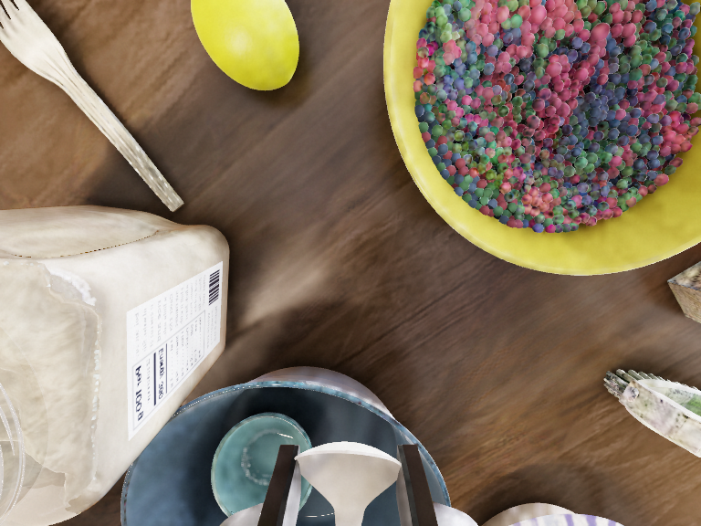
please estimate depth for the spot at (231, 444)
A) 23.2 cm
B) 45.5 cm
-> A
Pick the nearer of the spot at (386, 140) and the spoon seen at (347, 469).
A) the spot at (386, 140)
B) the spoon seen at (347, 469)
-> B
Work out how far the spot at (536, 57) is from the camera's viewpoint.
A) 5.9 cm
B) 29.9 cm
C) 10.1 cm
D) 17.4 cm
-> D
Estimate depth: the small multicoloured balls seen at (583, 133).
A) 11.1 cm
B) 6.8 cm
C) 18.0 cm
-> C
Which of the spot at (542, 356) or the yellow bowl seen at (639, 242) is the shorter distance from the camera?
A) the spot at (542, 356)
B) the yellow bowl seen at (639, 242)
-> B
closest to cam between the spot at (116, 400) and the spot at (348, 356)?
A) the spot at (116, 400)
B) the spot at (348, 356)
-> A
how far away is the small multicoloured balls seen at (583, 133) from the spoon seen at (347, 469)
A) 8.7 cm
B) 12.9 cm
C) 19.1 cm
-> C
What's the distance from my viewpoint to the spot at (473, 207)?
A) 10.1 cm
B) 18.2 cm
-> B
